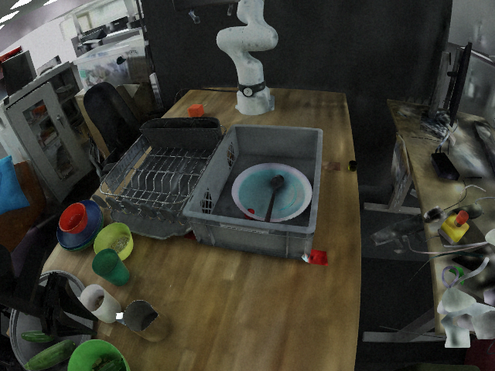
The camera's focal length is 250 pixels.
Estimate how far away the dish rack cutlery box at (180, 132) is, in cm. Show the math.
Actual span ≈ 10.8 cm
Endpoints: (180, 117), (180, 148)
Span in the image = 148 − 117 = 31 px
Depth = focal length × actual span ÷ span in the image = 250 × 10.8 ÷ 31 = 87.1 cm
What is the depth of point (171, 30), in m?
1.238
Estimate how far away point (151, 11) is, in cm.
116.6
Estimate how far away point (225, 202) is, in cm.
72.2
